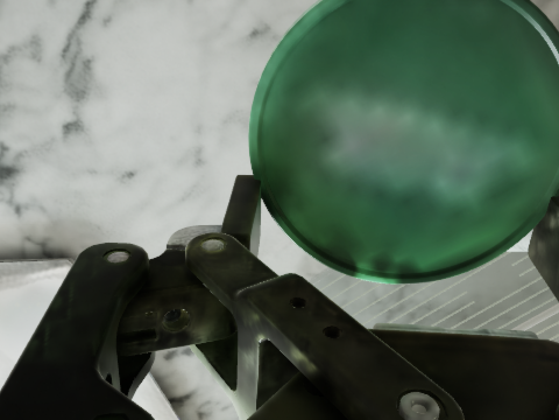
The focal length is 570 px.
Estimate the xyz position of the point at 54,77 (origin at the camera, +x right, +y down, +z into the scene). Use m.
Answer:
(-0.120, -0.071, 0.306)

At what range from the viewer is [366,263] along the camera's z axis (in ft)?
0.546

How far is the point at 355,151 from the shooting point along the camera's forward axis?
0.494ft

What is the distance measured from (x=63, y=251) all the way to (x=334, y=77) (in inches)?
10.40

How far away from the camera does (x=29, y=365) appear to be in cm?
8.5

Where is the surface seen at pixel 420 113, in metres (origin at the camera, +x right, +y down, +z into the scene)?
(0.036, -0.025, 0.145)

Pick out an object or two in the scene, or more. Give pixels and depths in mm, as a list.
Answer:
- green round lid (401, 170): 153 mm

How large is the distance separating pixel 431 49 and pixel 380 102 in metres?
0.017

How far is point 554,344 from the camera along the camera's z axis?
0.098 metres

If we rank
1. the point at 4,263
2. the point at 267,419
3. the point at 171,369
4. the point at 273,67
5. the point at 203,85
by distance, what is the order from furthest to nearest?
1. the point at 171,369
2. the point at 4,263
3. the point at 203,85
4. the point at 273,67
5. the point at 267,419

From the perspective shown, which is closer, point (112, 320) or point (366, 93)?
point (112, 320)

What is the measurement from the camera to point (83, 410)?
0.078 metres

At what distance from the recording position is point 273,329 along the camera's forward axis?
0.302 ft

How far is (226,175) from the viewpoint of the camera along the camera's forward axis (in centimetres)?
33.0

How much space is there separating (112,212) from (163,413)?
154 millimetres

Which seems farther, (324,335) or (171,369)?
(171,369)

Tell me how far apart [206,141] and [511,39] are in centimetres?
20.9

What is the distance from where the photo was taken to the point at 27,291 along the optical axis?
1.160 ft
